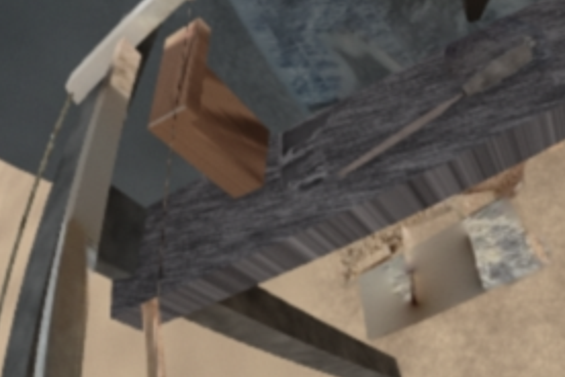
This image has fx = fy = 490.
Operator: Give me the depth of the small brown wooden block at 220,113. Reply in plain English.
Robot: Roughly 51.7 centimeters from the viewpoint.
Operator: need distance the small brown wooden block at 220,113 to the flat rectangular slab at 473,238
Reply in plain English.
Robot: I get 94.6 centimeters.
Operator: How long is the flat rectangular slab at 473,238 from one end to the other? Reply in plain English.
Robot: That's around 50.0 centimeters.
